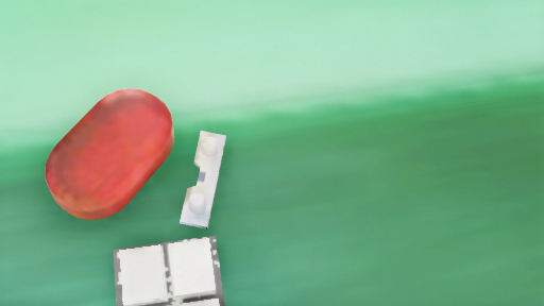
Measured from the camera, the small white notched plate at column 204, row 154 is 0.26 metres away.
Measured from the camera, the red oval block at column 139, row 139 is 0.25 metres away.
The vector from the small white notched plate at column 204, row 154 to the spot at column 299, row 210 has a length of 0.04 metres.
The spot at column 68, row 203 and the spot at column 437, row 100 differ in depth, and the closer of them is the spot at column 68, row 203.
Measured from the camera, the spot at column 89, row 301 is 0.23 metres away.
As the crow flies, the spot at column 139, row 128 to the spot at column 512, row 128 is 0.16 metres.
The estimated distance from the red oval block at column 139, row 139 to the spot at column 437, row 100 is 0.13 metres.
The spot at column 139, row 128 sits 0.25 metres from the camera.
